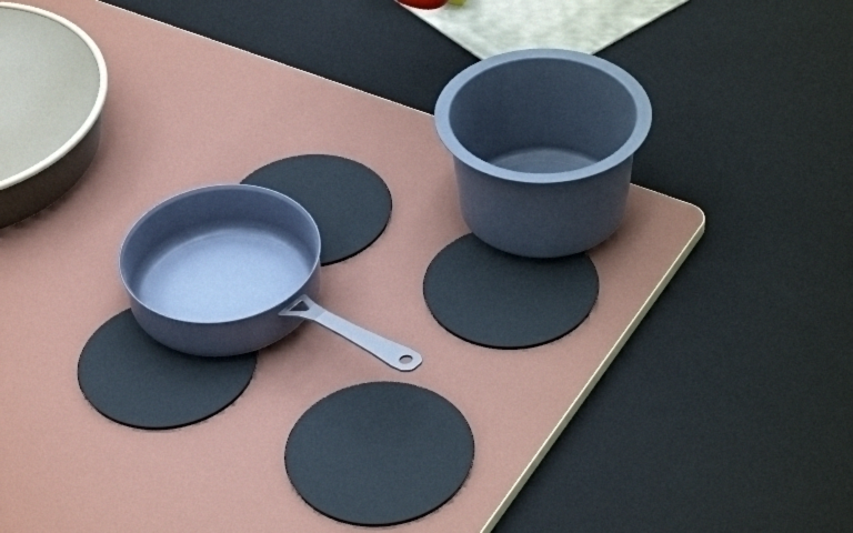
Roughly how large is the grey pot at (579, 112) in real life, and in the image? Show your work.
Actual size ≈ 13.4 cm
Opposite edges: (543, 48), (543, 257)
Size in the image = 257 − 48 = 209 px
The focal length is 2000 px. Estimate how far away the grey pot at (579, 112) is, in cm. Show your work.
Depth = focal length × actual size ÷ size in the image = 2000 × 13.4 ÷ 209 = 128.2 cm
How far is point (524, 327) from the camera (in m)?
1.170
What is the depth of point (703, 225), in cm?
123.4
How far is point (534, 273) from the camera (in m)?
1.202
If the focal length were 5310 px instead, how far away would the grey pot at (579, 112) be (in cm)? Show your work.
Depth = focal length × actual size ÷ size in the image = 5310 × 13.4 ÷ 209 = 340.4 cm
